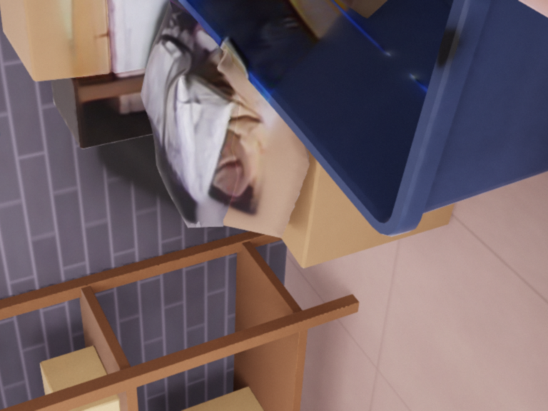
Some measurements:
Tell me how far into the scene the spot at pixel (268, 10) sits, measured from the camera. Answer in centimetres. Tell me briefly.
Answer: The spot at pixel (268, 10) is at a depth of 144.5 centimetres.
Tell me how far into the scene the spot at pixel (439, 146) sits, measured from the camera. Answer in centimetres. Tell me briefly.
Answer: The spot at pixel (439, 146) is at a depth of 96.6 centimetres.
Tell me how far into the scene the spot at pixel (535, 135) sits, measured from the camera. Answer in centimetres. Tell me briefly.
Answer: The spot at pixel (535, 135) is at a depth of 108.2 centimetres.
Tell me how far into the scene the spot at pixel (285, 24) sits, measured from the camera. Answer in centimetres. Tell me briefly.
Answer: The spot at pixel (285, 24) is at a depth of 141.5 centimetres.
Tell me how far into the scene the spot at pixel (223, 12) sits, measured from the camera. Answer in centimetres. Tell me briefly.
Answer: The spot at pixel (223, 12) is at a depth of 143.5 centimetres.
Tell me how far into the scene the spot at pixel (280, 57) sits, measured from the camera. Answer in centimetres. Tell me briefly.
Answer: The spot at pixel (280, 57) is at a depth of 134.1 centimetres.
